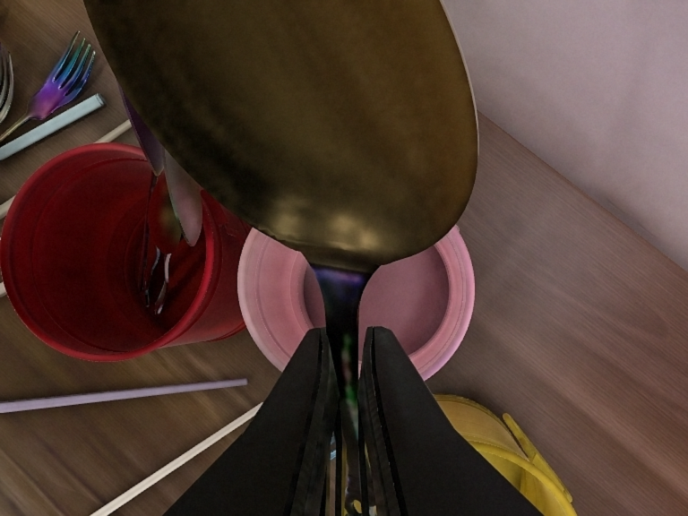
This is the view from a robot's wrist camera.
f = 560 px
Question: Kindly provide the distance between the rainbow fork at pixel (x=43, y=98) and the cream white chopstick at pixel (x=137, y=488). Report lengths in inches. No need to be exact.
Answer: 10 in.

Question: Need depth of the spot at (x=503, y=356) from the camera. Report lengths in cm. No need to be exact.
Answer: 32 cm.

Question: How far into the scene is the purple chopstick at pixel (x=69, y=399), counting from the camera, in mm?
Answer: 340 mm.

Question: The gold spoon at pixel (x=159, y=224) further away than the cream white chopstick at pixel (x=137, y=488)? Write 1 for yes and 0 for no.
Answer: 0

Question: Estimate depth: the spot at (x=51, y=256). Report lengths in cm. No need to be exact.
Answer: 26 cm.

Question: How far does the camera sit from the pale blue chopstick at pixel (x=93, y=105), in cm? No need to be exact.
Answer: 34 cm.

